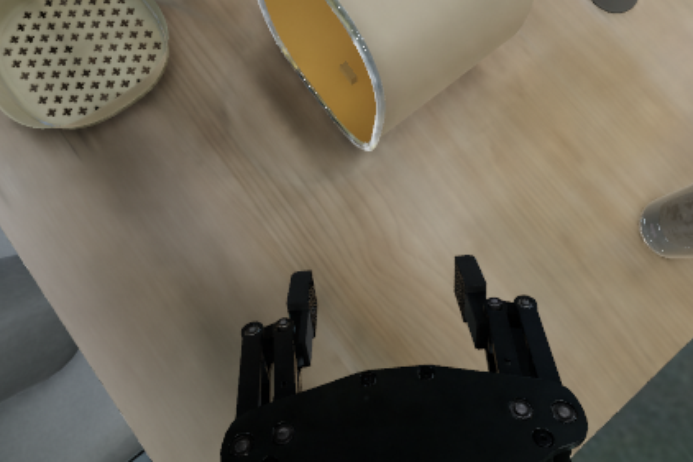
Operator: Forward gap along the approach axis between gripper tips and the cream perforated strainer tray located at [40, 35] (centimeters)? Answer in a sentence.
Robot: Along where the gripper points, the separation between its tips and the cream perforated strainer tray located at [40, 35] is 24.7 cm.
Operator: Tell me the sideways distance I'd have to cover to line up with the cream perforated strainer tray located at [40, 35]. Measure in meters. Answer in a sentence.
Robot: Measured left/right from the fingertips, the cream perforated strainer tray located at [40, 35] sits 0.252 m to the left.
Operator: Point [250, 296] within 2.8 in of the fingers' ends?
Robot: no
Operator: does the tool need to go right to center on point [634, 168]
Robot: yes
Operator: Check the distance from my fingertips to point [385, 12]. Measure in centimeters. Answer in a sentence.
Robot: The distance separating point [385, 12] from the fingertips is 13.8 cm.
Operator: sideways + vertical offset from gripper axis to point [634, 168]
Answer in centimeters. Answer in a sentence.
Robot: Aligning the claw with point [634, 168] in the gripper's frame takes 21.8 cm to the right and 3.8 cm down.
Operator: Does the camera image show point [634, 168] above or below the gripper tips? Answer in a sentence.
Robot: Point [634, 168] appears above the gripper tips in the camera image.
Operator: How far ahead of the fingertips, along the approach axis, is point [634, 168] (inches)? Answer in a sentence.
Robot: For the fingertips to be even with point [634, 168], the arm must advance 7.0 in.
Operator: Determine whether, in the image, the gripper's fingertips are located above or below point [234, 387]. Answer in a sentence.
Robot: The gripper's fingertips appear above point [234, 387] in the image.
